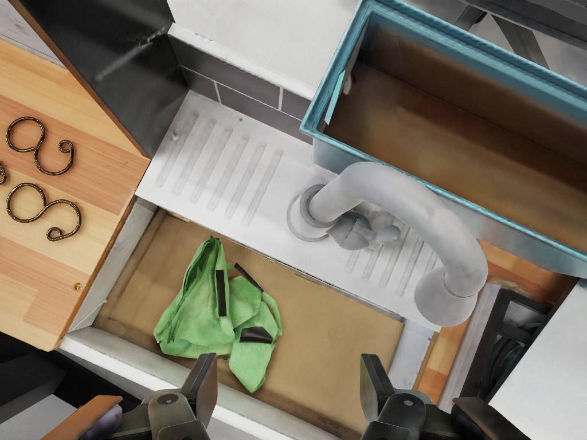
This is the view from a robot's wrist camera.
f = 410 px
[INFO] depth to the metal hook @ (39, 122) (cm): 39.0
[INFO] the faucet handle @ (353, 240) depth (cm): 34.0
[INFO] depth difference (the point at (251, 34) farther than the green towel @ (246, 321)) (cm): 57.0
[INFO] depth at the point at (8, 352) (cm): 86.0
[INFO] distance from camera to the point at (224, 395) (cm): 41.9
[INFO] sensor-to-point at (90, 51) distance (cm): 23.8
